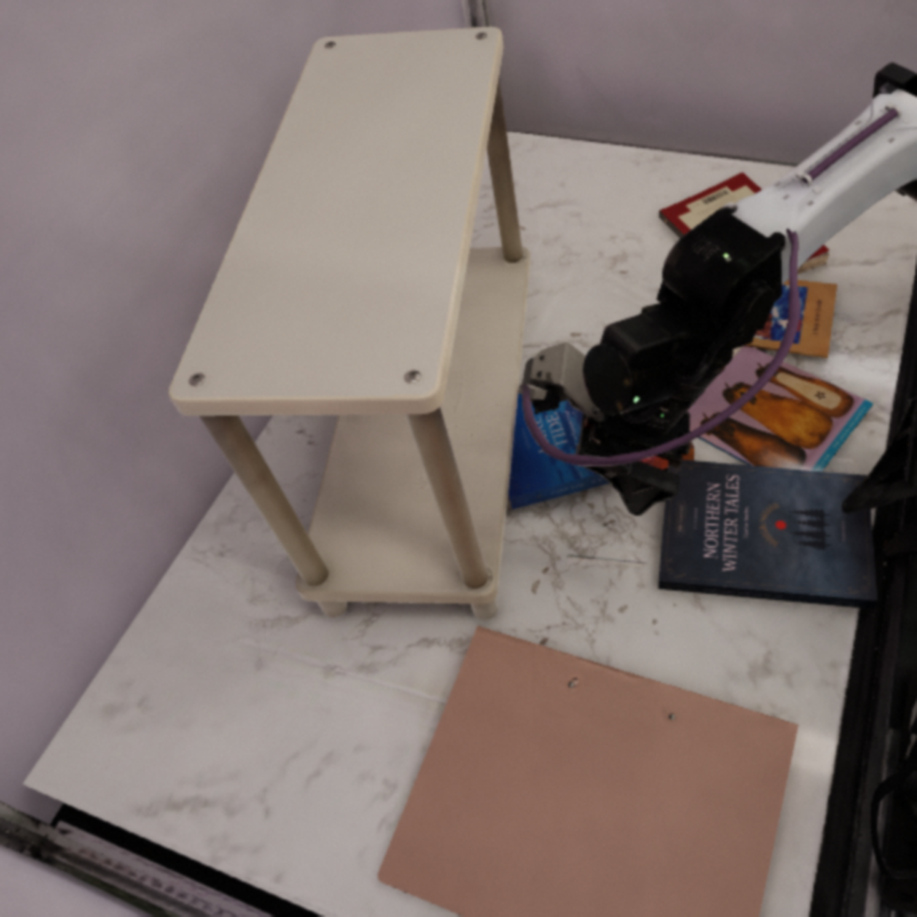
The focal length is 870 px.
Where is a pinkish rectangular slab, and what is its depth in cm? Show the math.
Location: (510, 752)
Endpoints: (425, 756), (770, 863)
Size in the image = sqrt((770 - 425)^2 + (863 - 756)^2) = 361 px
Physical size: about 30.6 cm
Distance from the camera = focal length * physical size / size in the image = 870 * 30.6 / 361 = 73.7 cm
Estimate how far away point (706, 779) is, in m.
0.744
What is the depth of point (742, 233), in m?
0.659
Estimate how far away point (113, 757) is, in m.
0.827
